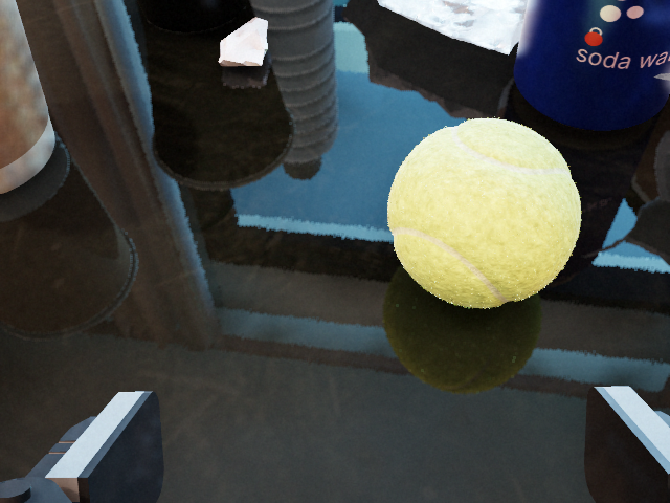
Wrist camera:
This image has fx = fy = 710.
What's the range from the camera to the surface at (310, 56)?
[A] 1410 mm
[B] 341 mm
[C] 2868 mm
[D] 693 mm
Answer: B
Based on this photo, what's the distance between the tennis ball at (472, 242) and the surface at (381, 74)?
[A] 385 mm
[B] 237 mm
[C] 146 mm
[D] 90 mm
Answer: C
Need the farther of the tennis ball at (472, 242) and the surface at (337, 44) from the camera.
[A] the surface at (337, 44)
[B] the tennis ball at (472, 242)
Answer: A
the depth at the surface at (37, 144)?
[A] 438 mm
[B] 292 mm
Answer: B
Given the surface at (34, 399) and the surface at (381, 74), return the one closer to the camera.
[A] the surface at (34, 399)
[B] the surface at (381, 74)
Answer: A
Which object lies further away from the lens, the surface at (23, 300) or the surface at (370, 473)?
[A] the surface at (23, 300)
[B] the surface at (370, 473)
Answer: A
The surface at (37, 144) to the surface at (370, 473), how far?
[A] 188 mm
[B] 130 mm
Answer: A
